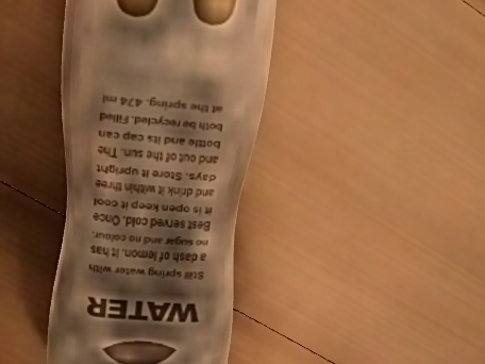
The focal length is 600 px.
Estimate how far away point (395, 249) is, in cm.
23.7
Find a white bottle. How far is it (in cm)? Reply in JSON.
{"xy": [140, 55], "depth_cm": 15.5}
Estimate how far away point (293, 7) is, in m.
0.21
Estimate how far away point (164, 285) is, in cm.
17.1
